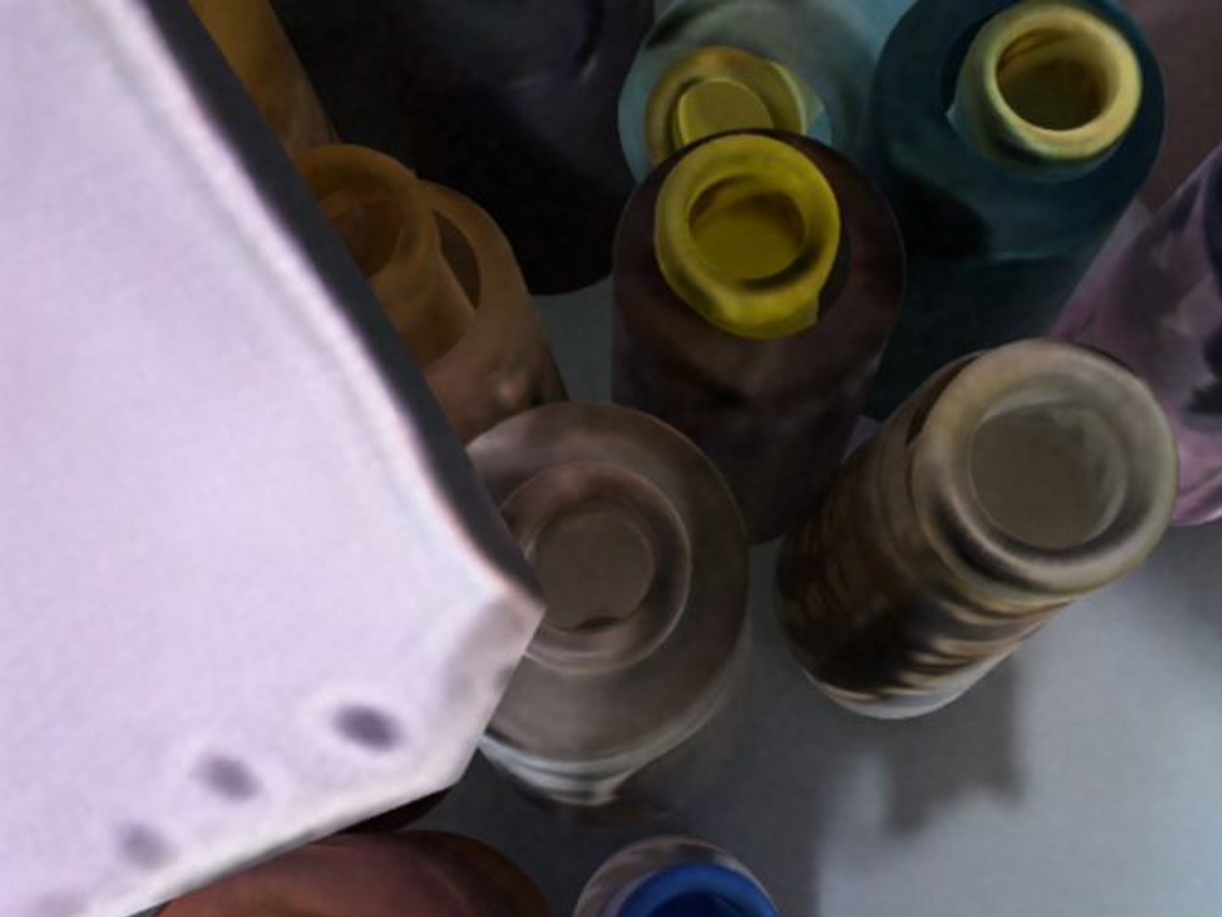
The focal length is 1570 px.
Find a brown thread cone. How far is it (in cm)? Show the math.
Location: (1050, 502)
Endpoints: (893, 413), (1045, 623)
Span in pixels = √((1045 - 893)² + (623 - 413)²) = 259 px
True span ≈ 3.4 cm
Distance from the camera = focal length × true span / span in pixels = 1570 × 3.4 / 259 = 20.6 cm
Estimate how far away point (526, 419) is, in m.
0.194
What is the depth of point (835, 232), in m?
0.204
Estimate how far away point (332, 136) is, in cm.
26.0
